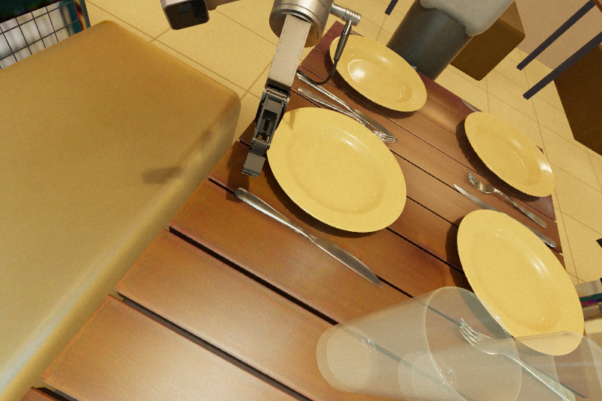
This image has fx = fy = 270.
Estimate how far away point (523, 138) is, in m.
0.617
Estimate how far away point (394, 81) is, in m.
0.594
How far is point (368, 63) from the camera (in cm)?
59.4
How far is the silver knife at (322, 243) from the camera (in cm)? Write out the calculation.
True span ≈ 21.8 cm
Opposite edges: (237, 189), (379, 279)
Span in pixels = √((379 − 237)² + (279 − 189)²) = 168 px
Distance from the camera = focal length × true span ÷ span in pixels = 270 × 21.8 ÷ 168 = 35.0 cm
